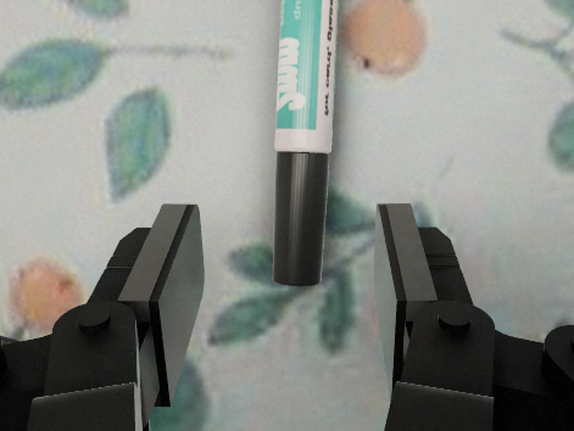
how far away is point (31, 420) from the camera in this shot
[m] Around 0.087 m
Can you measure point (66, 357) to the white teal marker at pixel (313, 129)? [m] Around 0.110 m
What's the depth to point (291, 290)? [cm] Around 21.8 cm
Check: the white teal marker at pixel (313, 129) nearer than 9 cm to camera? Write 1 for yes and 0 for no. 0
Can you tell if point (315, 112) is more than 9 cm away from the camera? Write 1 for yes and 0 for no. 1
